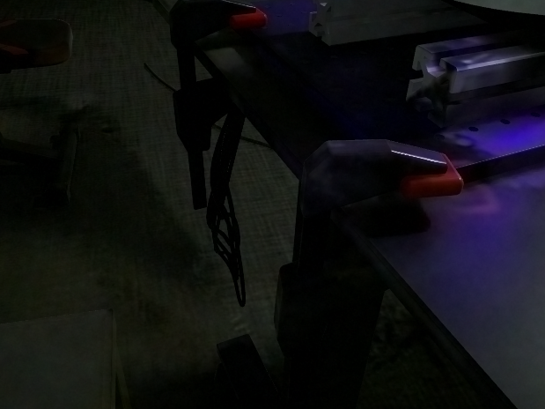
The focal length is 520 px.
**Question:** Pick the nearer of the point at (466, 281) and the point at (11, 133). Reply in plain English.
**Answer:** The point at (466, 281) is closest.

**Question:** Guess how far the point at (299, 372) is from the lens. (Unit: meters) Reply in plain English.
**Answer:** 0.34 metres from the camera.

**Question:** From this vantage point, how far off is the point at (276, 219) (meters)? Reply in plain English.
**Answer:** Around 1.44 metres.

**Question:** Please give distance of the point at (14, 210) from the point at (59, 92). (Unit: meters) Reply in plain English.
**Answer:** ~0.72 metres

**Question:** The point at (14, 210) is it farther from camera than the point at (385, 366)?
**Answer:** yes

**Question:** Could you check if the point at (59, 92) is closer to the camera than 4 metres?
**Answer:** yes

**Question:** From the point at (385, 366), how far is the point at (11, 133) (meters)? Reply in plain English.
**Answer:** Around 1.40 metres.

